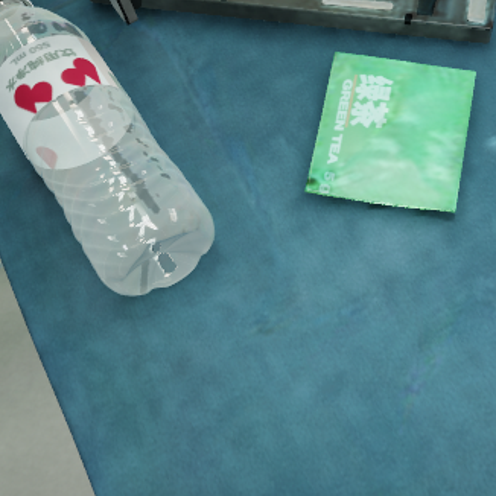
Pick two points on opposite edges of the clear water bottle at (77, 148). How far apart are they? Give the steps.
Physical span ~ 6.3 cm
Opposite edges: (39, 176), (136, 108)
Span in pixels = sqrt((136 - 39)**2 + (176 - 108)**2) = 118 px
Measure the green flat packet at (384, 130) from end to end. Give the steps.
Physical span ~ 8.6 cm
Opposite edges: (320, 121), (465, 143)
Span in pixels = sqrt((465 - 320)**2 + (143 - 121)**2) = 147 px
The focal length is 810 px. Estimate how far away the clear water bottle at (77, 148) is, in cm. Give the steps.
Depth = focal length * physical span / span in pixels = 810 * 6.3 / 118 = 43.2 cm
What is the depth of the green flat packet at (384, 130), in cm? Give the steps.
Depth = focal length * physical span / span in pixels = 810 * 8.6 / 147 = 47.4 cm
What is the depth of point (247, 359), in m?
0.42
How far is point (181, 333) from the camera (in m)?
0.43
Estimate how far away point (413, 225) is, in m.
0.45
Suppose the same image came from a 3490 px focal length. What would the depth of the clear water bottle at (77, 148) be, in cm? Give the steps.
Depth = focal length * physical span / span in pixels = 3490 * 6.3 / 118 = 186.3 cm
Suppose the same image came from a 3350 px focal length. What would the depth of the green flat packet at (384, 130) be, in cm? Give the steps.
Depth = focal length * physical span / span in pixels = 3350 * 8.6 / 147 = 196.0 cm
